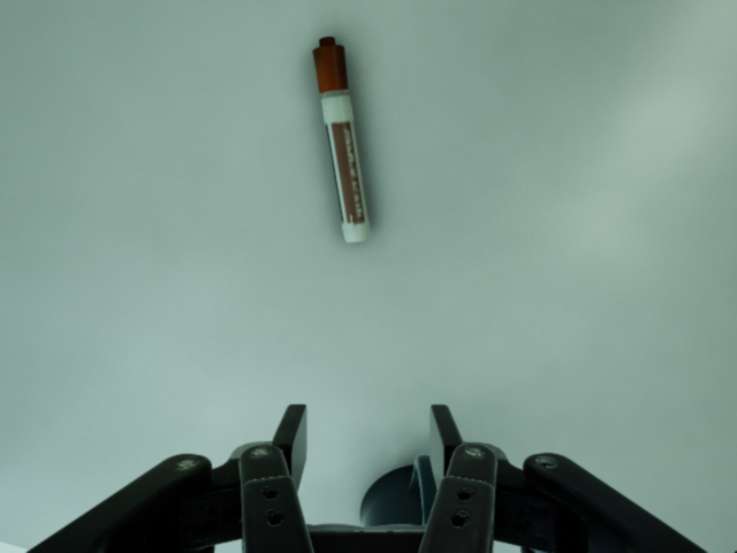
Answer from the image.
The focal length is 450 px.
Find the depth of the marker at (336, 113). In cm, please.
Around 26.4cm.
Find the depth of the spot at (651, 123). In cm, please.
Around 28.3cm.
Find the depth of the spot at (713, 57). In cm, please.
Around 27.1cm.
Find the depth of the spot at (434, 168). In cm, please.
Around 29.3cm.
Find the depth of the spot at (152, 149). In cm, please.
Around 29.0cm.
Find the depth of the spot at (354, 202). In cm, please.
Around 28.2cm.
